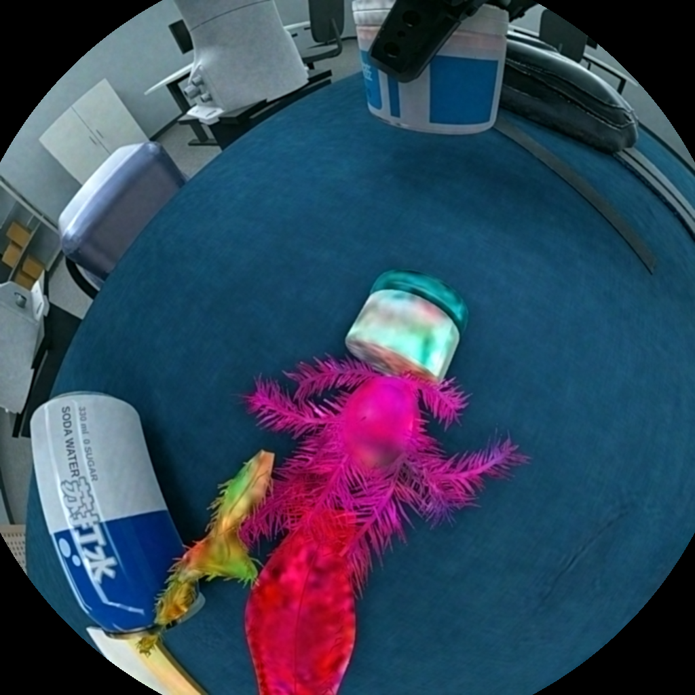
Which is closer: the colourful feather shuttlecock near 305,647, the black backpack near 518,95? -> The colourful feather shuttlecock.
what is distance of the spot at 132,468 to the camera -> Approx. 8.0 centimetres.
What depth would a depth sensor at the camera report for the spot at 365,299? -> Approx. 12.2 centimetres.
